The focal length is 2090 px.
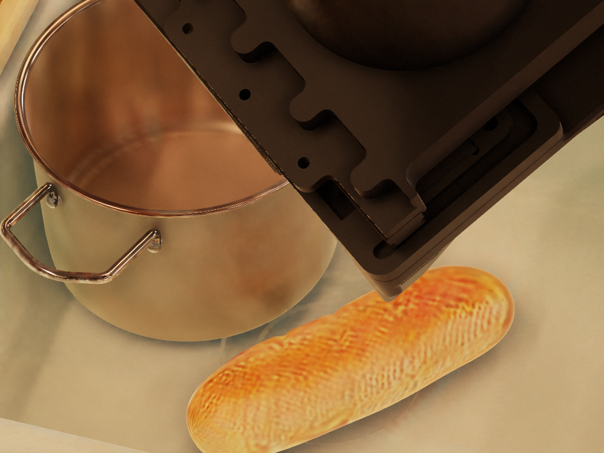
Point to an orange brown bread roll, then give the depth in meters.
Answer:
[436, 322], 0.598 meters

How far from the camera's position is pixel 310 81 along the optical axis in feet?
1.382

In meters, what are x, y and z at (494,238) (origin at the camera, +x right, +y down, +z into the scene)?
(0.060, 0.004, 0.653)

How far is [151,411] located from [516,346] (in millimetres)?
111

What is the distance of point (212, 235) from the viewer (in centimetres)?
58.6

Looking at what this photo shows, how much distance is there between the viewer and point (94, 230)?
1.948 ft

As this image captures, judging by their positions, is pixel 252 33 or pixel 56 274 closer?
pixel 252 33

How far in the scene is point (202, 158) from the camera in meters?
0.672

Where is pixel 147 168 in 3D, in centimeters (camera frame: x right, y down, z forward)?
(-5.0, -1.9, 66.9)

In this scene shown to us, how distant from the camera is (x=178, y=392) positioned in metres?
0.617

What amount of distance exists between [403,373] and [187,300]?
67mm

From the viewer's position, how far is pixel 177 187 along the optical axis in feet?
2.179

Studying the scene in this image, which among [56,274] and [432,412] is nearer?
[56,274]

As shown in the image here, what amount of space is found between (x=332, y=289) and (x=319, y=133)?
223mm

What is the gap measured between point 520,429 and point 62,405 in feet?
0.440

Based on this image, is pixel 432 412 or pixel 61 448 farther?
pixel 432 412

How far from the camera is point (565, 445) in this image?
0.602m

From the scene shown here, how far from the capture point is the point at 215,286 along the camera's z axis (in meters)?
0.604
